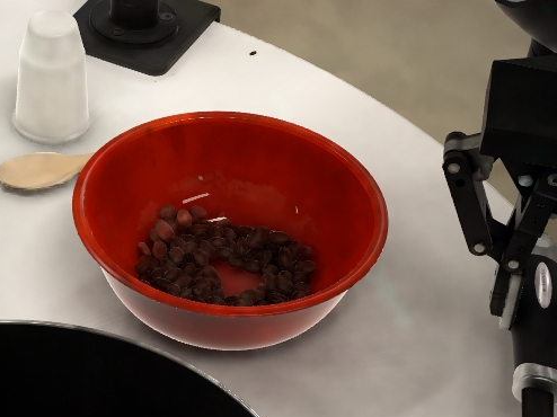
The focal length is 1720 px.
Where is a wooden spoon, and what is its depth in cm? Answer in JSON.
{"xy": [40, 176], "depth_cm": 97.9}
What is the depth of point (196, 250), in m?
0.923
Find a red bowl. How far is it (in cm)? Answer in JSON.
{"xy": [267, 168], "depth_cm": 94.9}
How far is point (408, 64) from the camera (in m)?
2.353
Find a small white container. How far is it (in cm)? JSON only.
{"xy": [61, 100], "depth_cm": 98.9}
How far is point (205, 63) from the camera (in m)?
1.077
